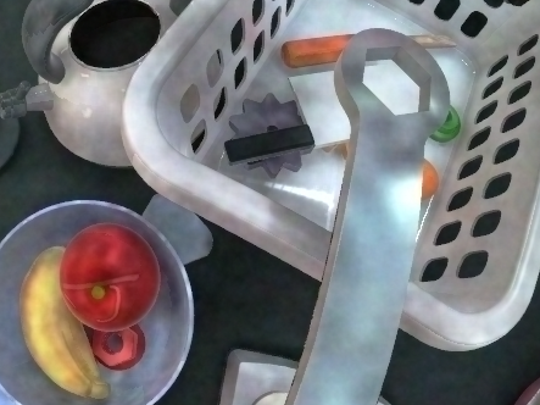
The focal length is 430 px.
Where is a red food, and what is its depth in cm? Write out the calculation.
Pixel: (110, 262)
Edge pixels: (109, 223), (109, 331)
Size in the image = 331 - 223 = 108 px
Real size ≈ 5.6 cm
Depth = focal length · real size / size in the image = 430 · 5.6 / 108 = 22.3 cm
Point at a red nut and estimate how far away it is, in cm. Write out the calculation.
Pixel: (133, 349)
Edge pixels: (92, 352), (146, 344)
Size in the image = √((146 - 92)² + (352 - 344)²) = 55 px
Real size ≈ 3.3 cm
Depth = focal length · real size / size in the image = 430 · 3.3 / 55 = 25.8 cm
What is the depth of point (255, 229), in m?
0.16
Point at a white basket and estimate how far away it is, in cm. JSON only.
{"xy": [279, 217], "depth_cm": 16.0}
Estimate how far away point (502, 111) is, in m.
0.22
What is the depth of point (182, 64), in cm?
17.6
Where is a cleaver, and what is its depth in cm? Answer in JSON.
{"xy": [309, 92], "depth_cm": 25.5}
